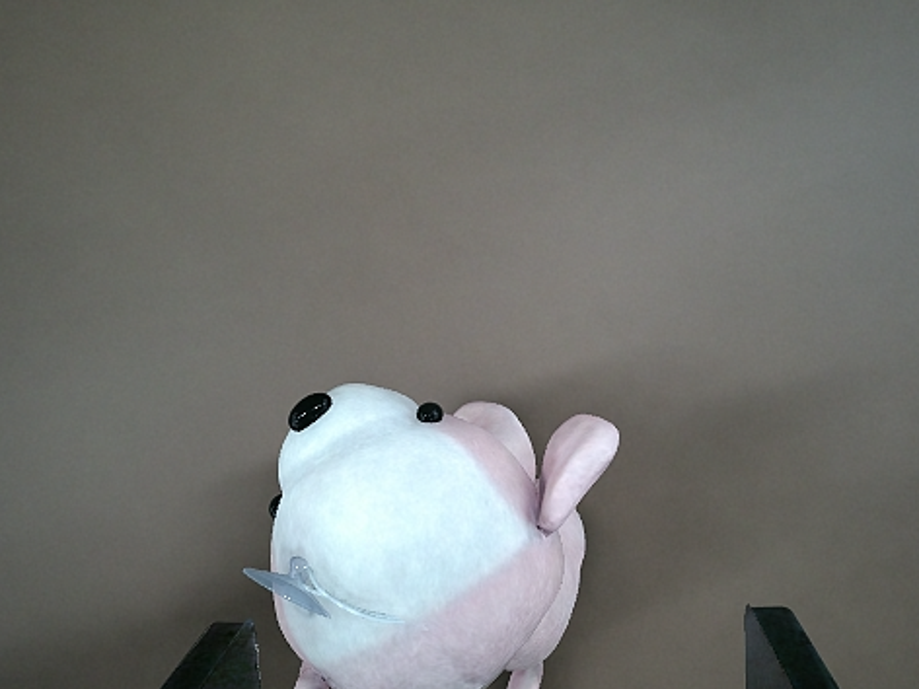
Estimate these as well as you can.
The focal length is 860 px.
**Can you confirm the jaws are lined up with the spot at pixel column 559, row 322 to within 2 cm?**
nope

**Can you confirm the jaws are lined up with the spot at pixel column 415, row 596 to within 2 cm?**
nope

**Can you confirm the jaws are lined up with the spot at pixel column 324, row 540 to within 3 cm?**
nope

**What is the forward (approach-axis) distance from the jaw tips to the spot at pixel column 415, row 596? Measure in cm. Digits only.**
9.6

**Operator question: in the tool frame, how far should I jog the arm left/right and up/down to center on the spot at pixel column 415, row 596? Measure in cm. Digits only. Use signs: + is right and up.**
-3.2, -3.6

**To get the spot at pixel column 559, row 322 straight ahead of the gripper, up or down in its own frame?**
up

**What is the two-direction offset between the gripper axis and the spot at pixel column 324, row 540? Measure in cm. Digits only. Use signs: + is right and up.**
-6.0, -2.0

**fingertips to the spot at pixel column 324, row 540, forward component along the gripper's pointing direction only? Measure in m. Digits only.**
0.102

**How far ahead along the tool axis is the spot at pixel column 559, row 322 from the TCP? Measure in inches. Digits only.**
11.0

